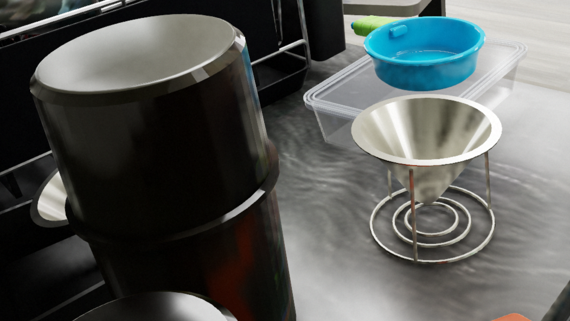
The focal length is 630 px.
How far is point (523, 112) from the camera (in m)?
0.642
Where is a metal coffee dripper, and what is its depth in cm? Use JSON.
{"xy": [422, 137], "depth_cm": 49.9}
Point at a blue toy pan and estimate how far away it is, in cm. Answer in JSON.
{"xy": [449, 45], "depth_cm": 67.0}
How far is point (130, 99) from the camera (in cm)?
28.5
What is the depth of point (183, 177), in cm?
30.8
